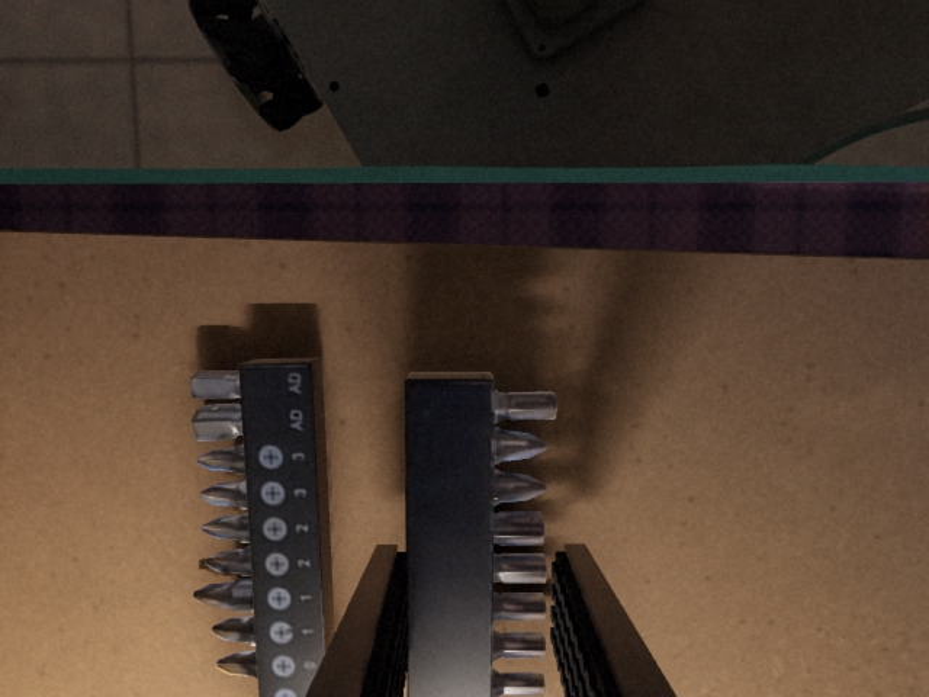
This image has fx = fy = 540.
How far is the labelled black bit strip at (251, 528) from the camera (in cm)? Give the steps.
Actual size ≈ 3.0 cm
Endpoints: (202, 531), (329, 525)
Size in pixels = sqrt((329 - 202)^2 + (531 - 525)^2) = 127 px
Depth = focal length * actual size / size in pixels = 540 * 3.0 / 127 = 12.8 cm
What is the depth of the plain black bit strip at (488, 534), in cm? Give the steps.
Actual size ≈ 2.7 cm
Endpoints: (405, 534), (544, 534)
Size in pixels = 544 - 405 = 139 px
Depth = focal length * actual size / size in pixels = 540 * 2.7 / 139 = 10.5 cm
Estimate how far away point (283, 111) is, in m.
0.70
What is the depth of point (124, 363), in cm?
13.1
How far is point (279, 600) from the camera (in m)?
0.13
